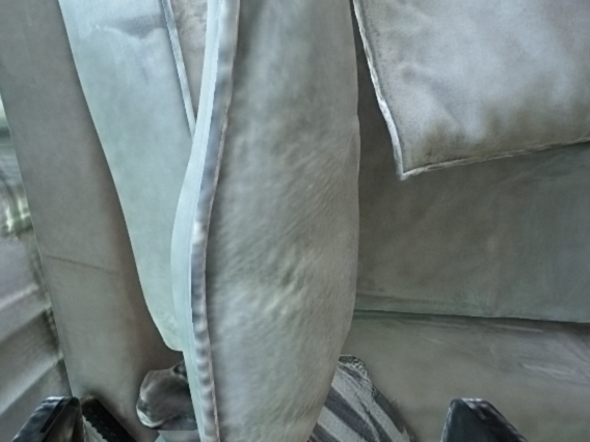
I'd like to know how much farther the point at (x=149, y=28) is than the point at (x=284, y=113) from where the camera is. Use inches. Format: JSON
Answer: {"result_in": 4.9}
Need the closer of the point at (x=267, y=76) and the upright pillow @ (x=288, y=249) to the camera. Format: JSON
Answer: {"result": "point at (x=267, y=76)"}
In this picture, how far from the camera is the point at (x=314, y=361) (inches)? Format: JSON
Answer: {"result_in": 7.4}
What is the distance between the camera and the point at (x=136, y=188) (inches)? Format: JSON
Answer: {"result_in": 12.7}
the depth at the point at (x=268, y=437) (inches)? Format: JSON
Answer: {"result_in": 6.6}
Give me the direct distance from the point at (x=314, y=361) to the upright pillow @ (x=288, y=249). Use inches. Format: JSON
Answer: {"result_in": 2.8}
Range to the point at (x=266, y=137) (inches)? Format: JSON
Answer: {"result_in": 5.8}
